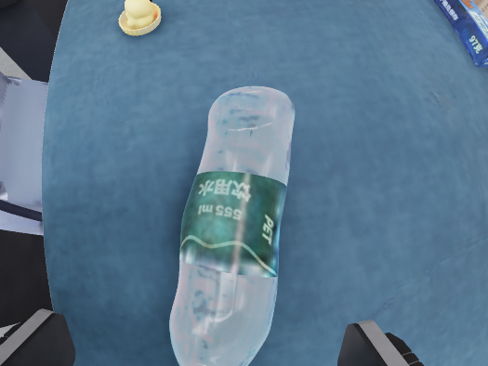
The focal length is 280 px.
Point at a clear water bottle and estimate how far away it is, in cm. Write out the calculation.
Position in the image: (252, 175)
Edge pixels: (180, 236), (278, 248)
Size in the image = sqrt((278 - 180)^2 + (248 - 236)^2) = 99 px
Actual size ≈ 5.9 cm
Depth = focal length * actual size / size in the image = 280 * 5.9 / 99 = 16.7 cm
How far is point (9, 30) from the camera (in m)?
0.38
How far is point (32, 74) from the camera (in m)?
0.52
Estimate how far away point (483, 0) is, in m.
0.45
